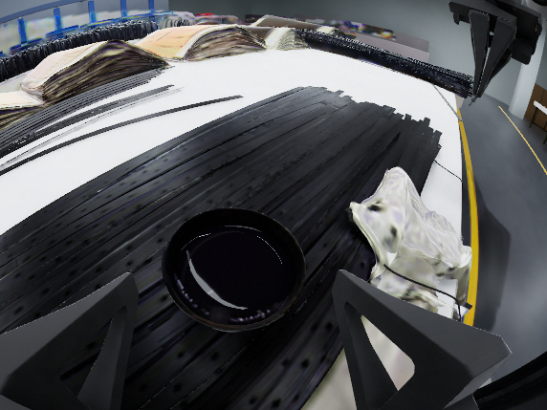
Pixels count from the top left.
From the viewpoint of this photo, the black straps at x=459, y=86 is 75.6 centimeters away.
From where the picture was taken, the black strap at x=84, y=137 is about 28.3 centimeters away.
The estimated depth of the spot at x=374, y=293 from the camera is 8.4 centimeters.
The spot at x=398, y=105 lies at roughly 49.0 centimeters from the camera.
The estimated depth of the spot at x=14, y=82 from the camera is 89.3 centimeters.
